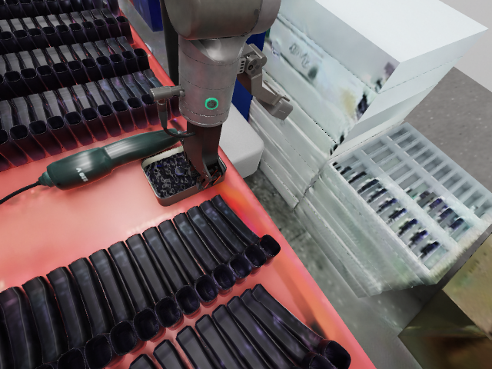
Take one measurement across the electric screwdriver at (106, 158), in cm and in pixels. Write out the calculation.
Real size ≈ 4.6 cm
Opposite edges: (102, 146), (112, 172)
Apparent size = √((112 − 102)² + (172 − 146)²) = 28 px
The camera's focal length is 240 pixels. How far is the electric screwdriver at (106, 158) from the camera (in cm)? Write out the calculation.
Depth = focal length × real size / apparent size = 240 × 4.6 / 28 = 39.4 cm
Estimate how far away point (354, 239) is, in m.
0.975
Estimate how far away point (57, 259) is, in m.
0.345
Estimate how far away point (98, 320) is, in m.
0.300
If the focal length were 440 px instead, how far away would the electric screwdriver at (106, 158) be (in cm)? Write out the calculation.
Depth = focal length × real size / apparent size = 440 × 4.6 / 28 = 72.3 cm
